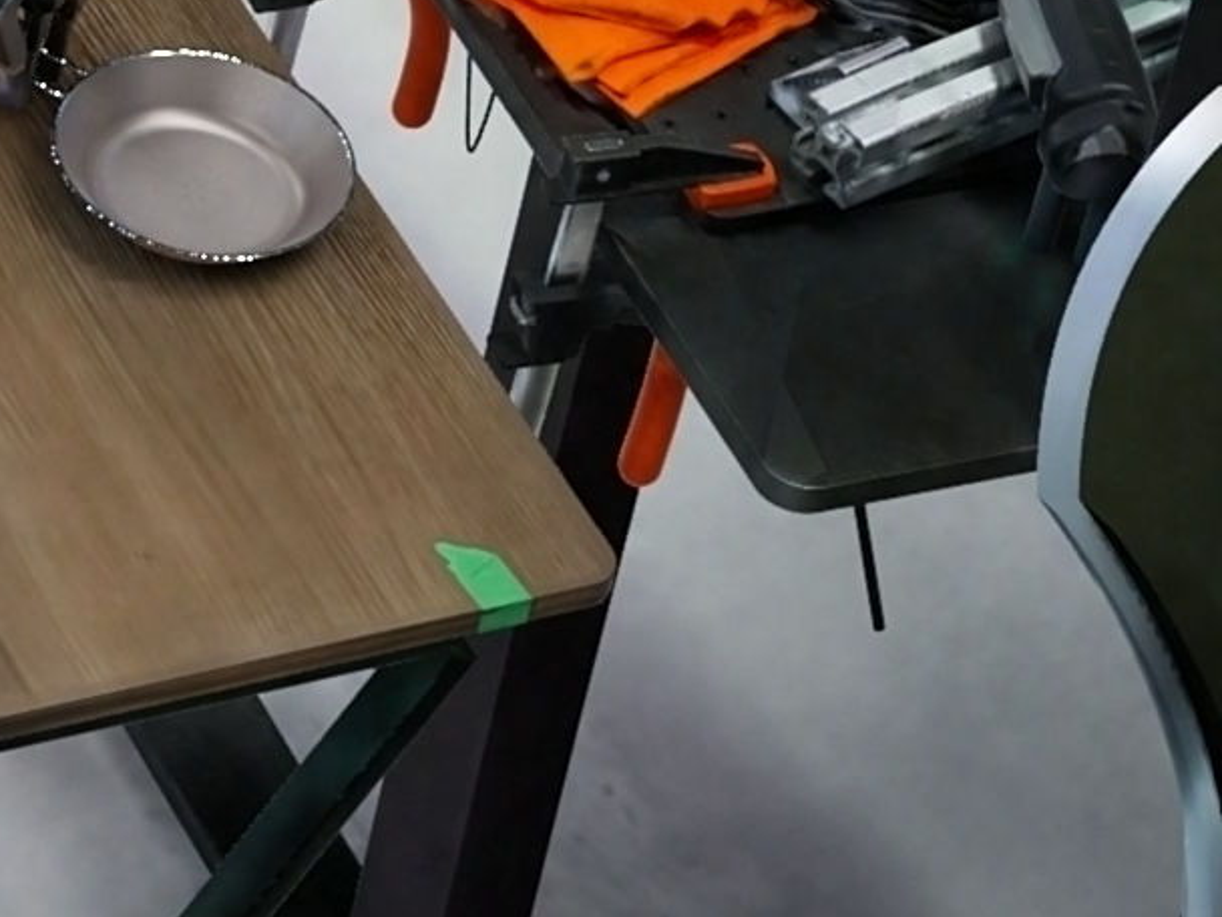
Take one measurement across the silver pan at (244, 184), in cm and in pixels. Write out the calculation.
Physical size ≈ 13.5 cm
Opposite edges: (54, 153), (355, 158)
Size in the image = √((355 - 54)² + (158 - 153)²) = 301 px
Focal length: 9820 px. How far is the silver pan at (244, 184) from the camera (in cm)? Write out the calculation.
Depth = focal length × physical size / size in the image = 9820 × 13.5 / 301 = 440.4 cm
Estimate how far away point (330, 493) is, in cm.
420.8
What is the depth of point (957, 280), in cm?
432.2
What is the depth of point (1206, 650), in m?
3.706
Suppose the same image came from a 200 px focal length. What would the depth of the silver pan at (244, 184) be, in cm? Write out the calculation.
Depth = focal length × physical size / size in the image = 200 × 13.5 / 301 = 9.0 cm
